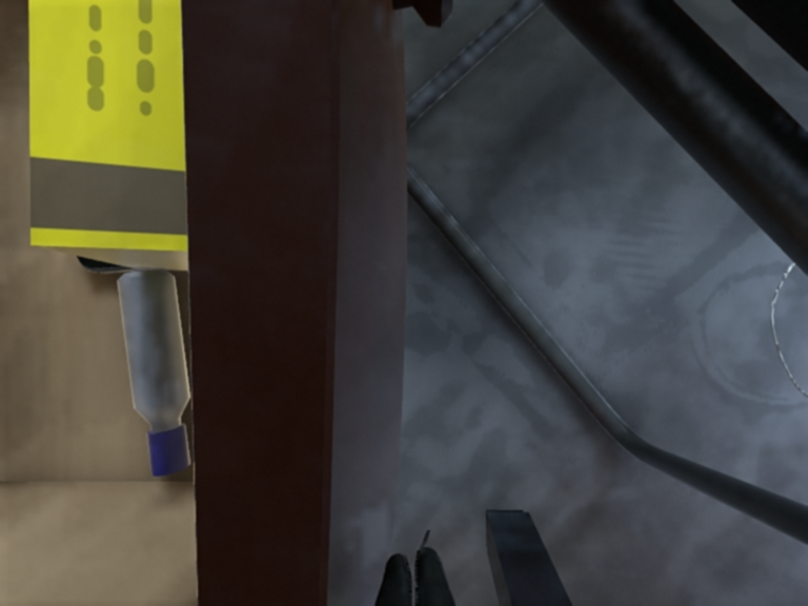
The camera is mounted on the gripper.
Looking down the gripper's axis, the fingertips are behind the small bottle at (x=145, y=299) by 126 mm.
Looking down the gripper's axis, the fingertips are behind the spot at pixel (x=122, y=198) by 59 mm.
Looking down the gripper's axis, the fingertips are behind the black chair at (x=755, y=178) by 58 mm.
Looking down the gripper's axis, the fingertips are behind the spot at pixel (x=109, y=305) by 149 mm.
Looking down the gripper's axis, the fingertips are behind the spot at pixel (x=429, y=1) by 99 mm.
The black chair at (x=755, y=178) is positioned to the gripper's right.
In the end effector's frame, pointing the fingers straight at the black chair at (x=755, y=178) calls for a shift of 97 mm to the right and 80 mm up.
